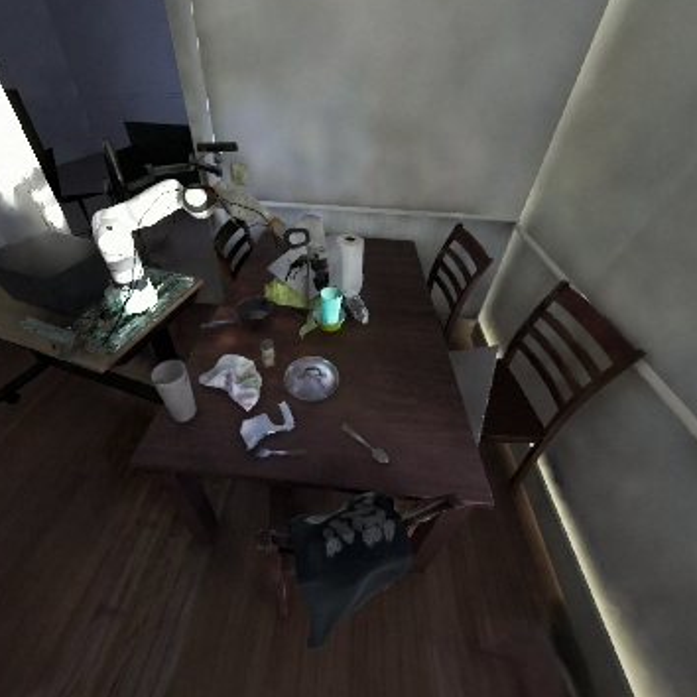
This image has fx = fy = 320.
> If I'm looking through this camera, how far away is the white cloth seen at [235, 382]?
approximately 1051 mm
> Measure how far the tall white cup seen at [168, 373] and the metal pot lid seen at [314, 382] are from each other.
approximately 466 mm
> Has the metal pot lid seen at [314, 382] got more than 560 mm of space between it and the camera?
yep
> Depth estimate for the tall white cup seen at [168, 373], please.
approximately 928 mm
